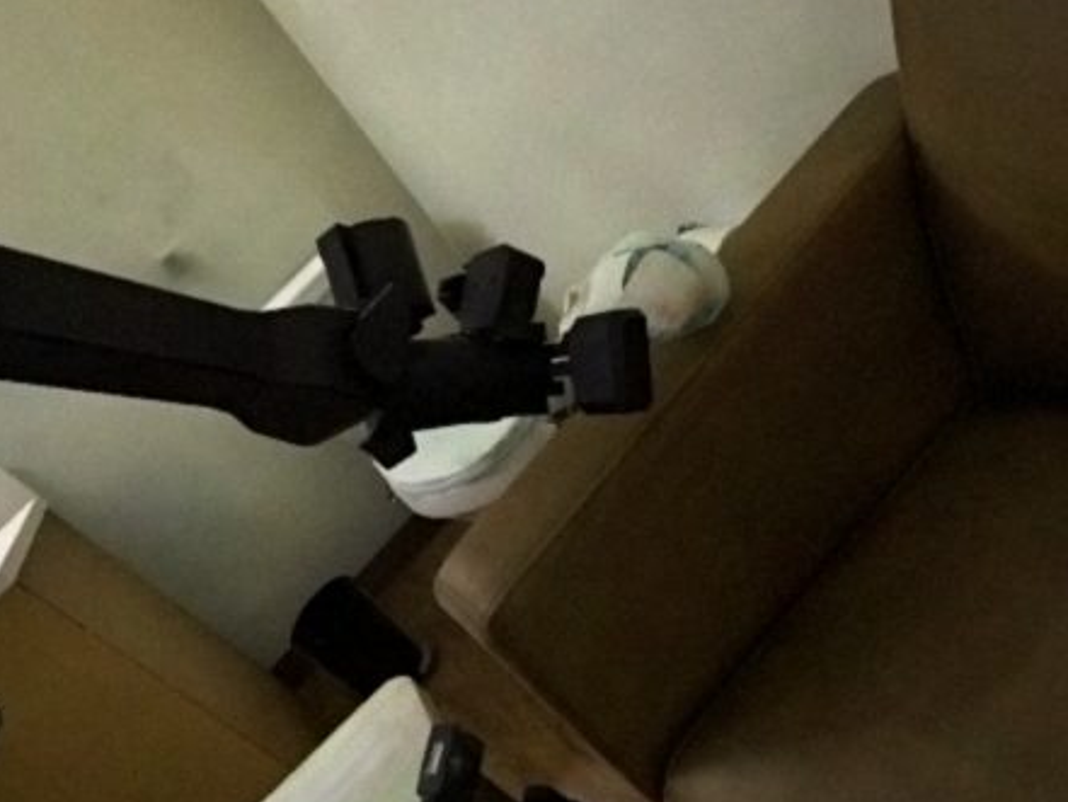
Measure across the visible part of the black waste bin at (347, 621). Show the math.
Real size ≈ 18.0 cm
Edge pixels: (336, 678), (387, 614)
Apparent size = √((387 − 336)² + (678 − 614)²) = 82 px
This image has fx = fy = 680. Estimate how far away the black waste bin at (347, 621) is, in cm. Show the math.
Depth = focal length × real size ÷ apparent size = 680 × 18.0 ÷ 82 = 149.3 cm
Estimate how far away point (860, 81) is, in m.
0.779
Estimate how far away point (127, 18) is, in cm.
150.8
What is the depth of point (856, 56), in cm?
76.3
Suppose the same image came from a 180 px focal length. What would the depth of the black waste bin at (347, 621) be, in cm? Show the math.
Depth = focal length × real size ÷ apparent size = 180 × 18.0 ÷ 82 = 39.5 cm
